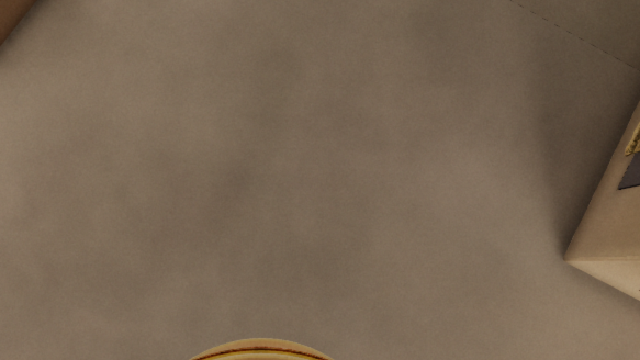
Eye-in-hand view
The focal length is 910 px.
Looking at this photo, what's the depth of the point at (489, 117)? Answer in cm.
40.3
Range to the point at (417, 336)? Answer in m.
0.392
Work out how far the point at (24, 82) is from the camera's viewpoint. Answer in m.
0.391
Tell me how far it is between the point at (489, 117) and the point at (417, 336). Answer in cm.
10.0
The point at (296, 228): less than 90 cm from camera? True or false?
True.
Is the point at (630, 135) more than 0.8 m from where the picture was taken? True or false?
False.
